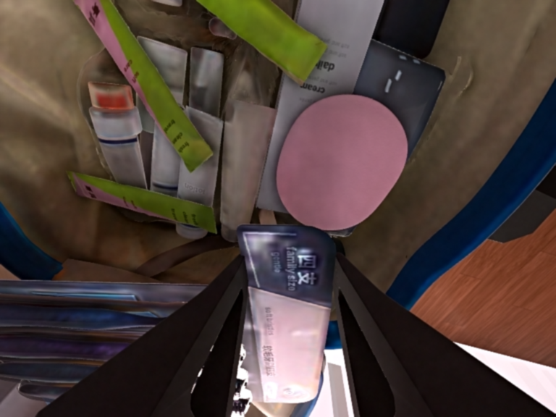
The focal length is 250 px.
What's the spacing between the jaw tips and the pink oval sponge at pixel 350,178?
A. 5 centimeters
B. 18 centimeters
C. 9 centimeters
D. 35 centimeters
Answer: C.
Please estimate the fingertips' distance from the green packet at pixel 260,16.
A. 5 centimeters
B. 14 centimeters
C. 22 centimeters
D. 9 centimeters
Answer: B.
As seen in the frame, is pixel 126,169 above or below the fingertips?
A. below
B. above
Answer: B.
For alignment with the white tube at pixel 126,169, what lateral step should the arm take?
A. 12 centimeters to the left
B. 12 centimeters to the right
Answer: A.
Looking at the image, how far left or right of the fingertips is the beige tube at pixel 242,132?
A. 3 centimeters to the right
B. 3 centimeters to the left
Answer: B.
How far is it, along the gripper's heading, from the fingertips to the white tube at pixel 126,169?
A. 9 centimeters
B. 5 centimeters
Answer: A.
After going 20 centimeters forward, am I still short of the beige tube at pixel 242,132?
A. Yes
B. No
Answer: B.
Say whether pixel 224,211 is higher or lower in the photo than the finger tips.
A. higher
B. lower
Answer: A.
